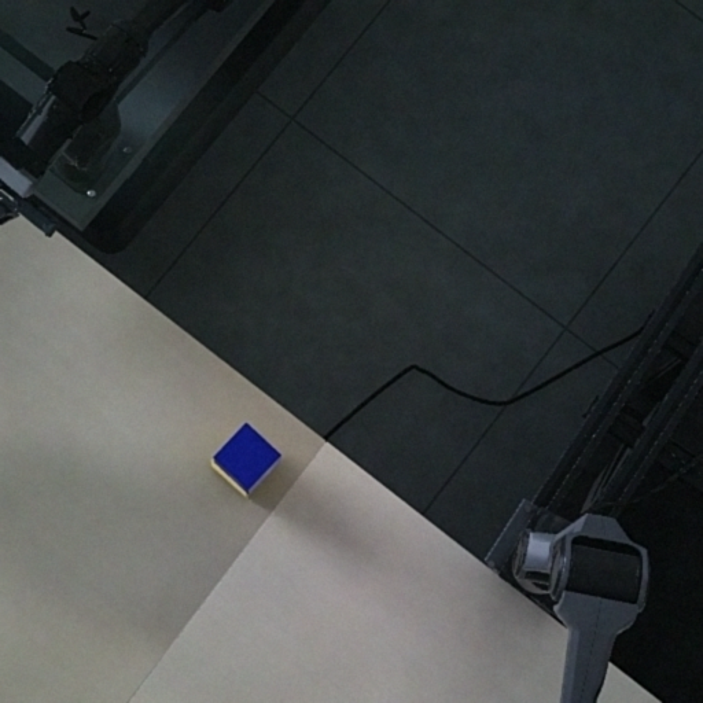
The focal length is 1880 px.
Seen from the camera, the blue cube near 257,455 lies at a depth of 2.31 metres.
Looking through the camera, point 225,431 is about 2.44 metres away.
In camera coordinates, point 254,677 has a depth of 2.38 metres.
